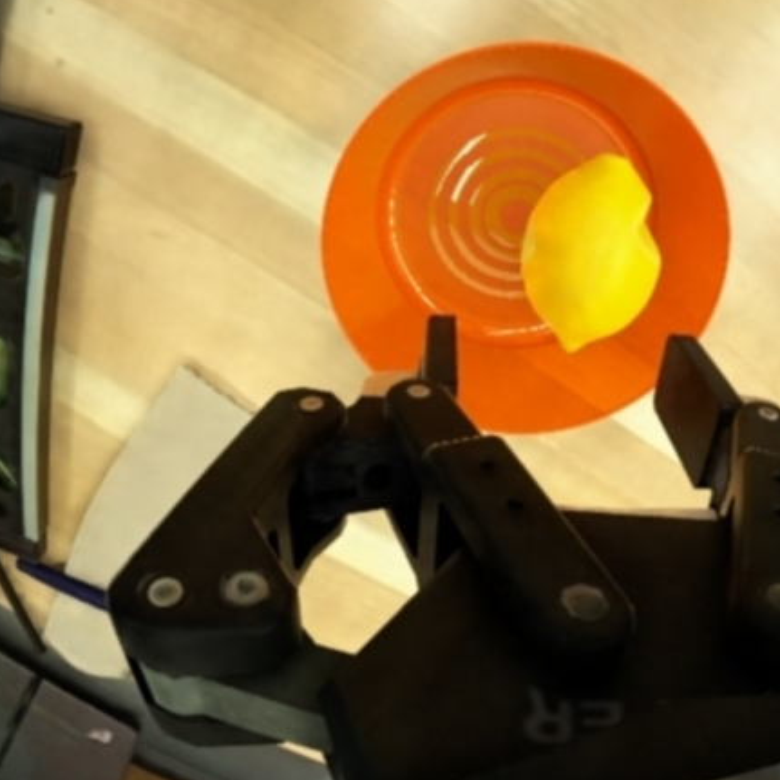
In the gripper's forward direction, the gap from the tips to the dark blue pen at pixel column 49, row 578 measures 3 inches.
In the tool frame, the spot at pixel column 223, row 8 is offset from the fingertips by 4 inches left, 4 inches up and 3 inches forward.
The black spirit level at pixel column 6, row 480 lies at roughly 11 inches from the camera.
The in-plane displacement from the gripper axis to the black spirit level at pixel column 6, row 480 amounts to 9 inches left and 4 inches down.
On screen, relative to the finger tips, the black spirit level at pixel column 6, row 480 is lower.
